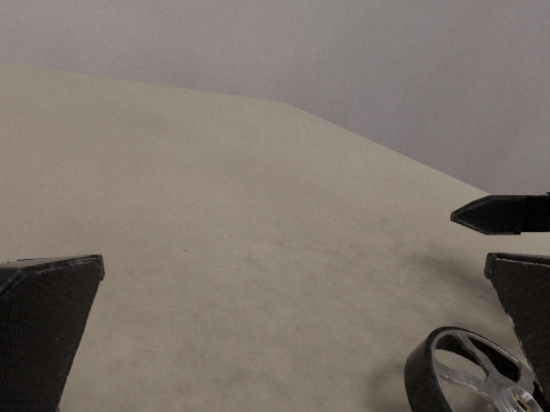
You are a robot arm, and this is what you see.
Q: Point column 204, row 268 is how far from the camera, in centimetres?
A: 27.3 centimetres.
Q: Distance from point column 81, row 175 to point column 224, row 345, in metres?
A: 0.202 metres.
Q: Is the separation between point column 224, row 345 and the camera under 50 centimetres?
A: Yes.
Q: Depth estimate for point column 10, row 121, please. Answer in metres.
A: 0.410 metres.
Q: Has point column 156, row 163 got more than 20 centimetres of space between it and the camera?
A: Yes.
